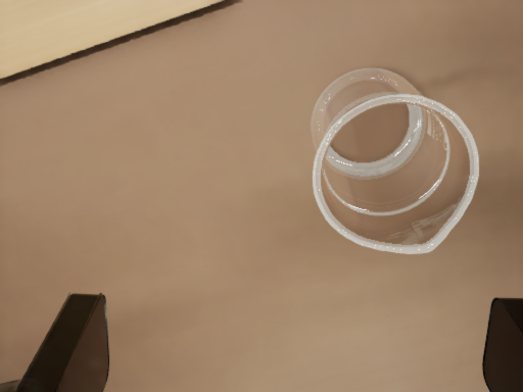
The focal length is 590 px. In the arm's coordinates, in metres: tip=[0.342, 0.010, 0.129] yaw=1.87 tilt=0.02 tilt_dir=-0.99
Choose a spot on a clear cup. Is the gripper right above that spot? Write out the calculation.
Clear cup: at (380, 188)
Going straight down, the gripper lands at: (290, 165)
Offset right in the image ≈ 0.030 m
Offset up in the image ≈ 0.008 m, after correcting for the viewing angle (in raw pixels, the point is below the landing spot)
Image right, in the arm's axes = (cos(yaw), sin(yaw)) = (cos(1.87), sin(1.87)) = (-0.295, 0.956)
Image up, in the arm's axes = (-sin(yaw), cos(yaw)) = (-0.956, -0.295)
Move = offset right × image right + offset up × image up = 0.030 × (-0.295, 0.956) + 0.008 × (-0.956, -0.295) = (-0.016, 0.026) m
New position = tip + move = (0.342, 0.010) + (-0.016, 0.026) = (0.326, 0.036) m
Distance to move = √((-0.016)² + 0.026²) = 0.031 m
Lined up (within 0.02 m)? 0.031 ≥ 0.02, so no
